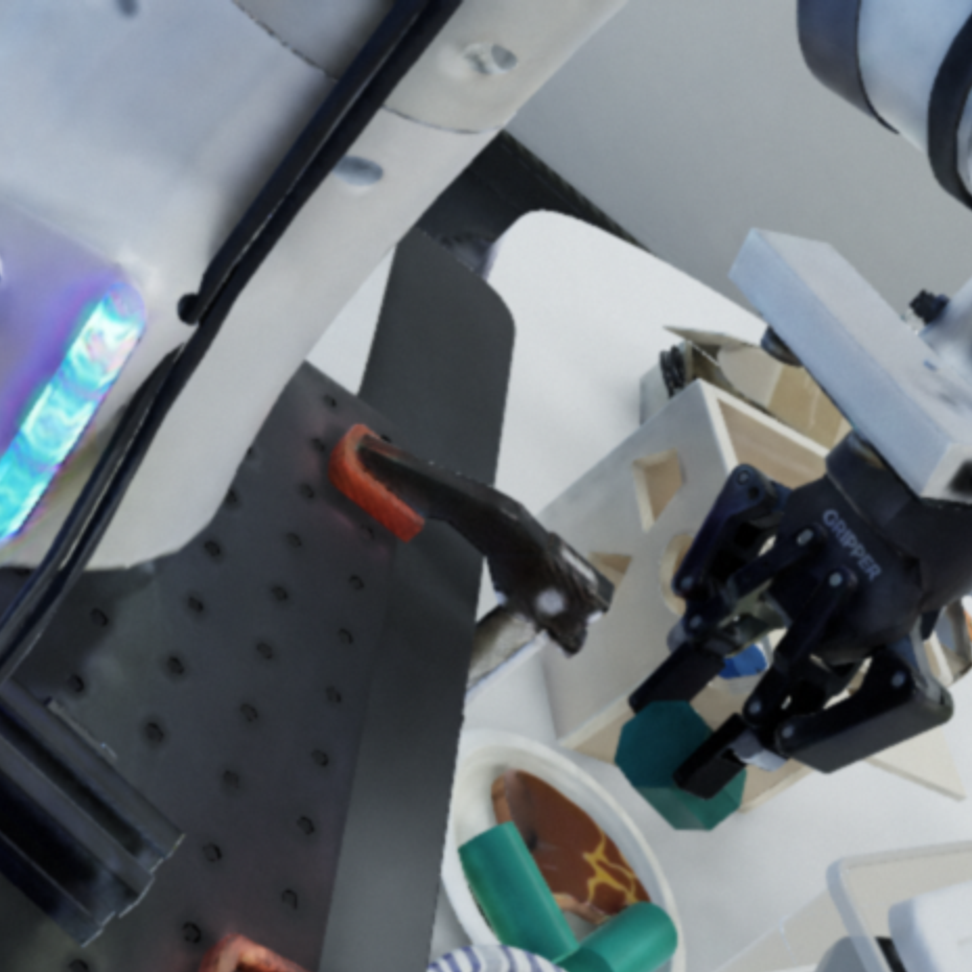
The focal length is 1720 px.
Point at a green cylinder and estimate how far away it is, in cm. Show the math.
Position in the image: (529, 897)
Endpoints: (485, 916), (545, 883)
Span in the image = sqrt((545 - 485)^2 + (916 - 883)^2) = 68 px
True span ≈ 2.9 cm
Depth = focal length * true span / span in the image = 1720 * 2.9 / 68 = 73.4 cm
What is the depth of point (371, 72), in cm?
32.3
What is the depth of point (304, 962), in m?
0.445
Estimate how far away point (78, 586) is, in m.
0.471
